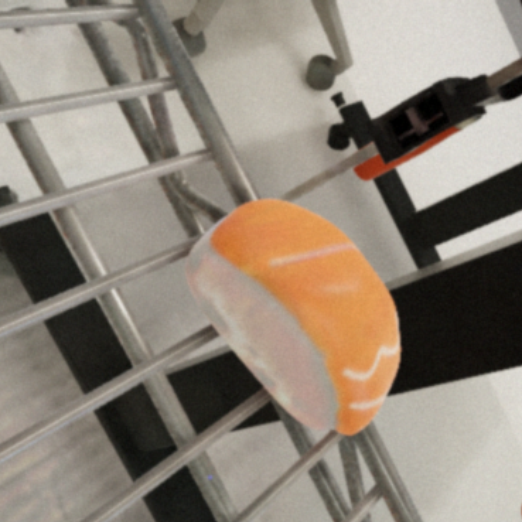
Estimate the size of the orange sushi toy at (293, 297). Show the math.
Actual size ≈ 5.6 cm
Endpoints: (225, 216), (383, 402)
Size in the image = √((383 - 225)² + (402 - 216)²) = 244 px
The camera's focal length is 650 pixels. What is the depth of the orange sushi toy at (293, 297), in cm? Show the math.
Distance from the camera = focal length × actual size / size in the image = 650 × 5.6 / 244 = 14.9 cm
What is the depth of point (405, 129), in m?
0.313
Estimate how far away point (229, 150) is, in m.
0.167
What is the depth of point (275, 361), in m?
0.147
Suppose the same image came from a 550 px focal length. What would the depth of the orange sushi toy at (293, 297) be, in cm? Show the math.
Distance from the camera = focal length × actual size / size in the image = 550 × 5.6 / 244 = 12.6 cm
